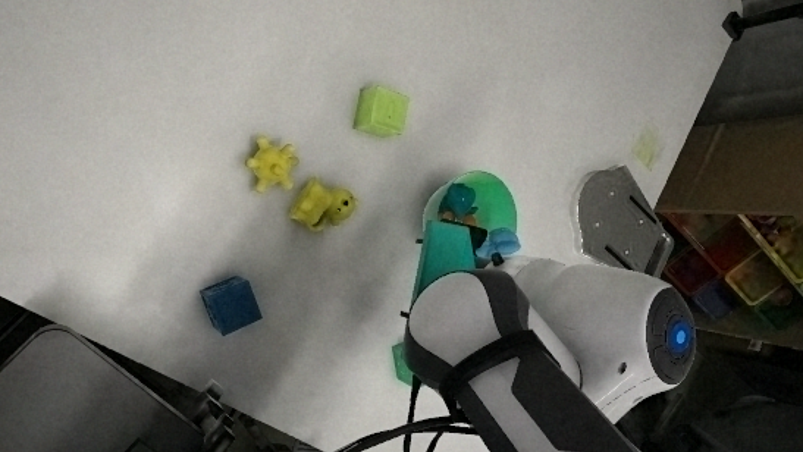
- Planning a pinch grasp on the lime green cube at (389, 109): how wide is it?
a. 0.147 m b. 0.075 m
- b
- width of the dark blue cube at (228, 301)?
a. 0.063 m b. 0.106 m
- a
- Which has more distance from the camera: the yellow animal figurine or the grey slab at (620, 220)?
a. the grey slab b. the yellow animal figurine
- a
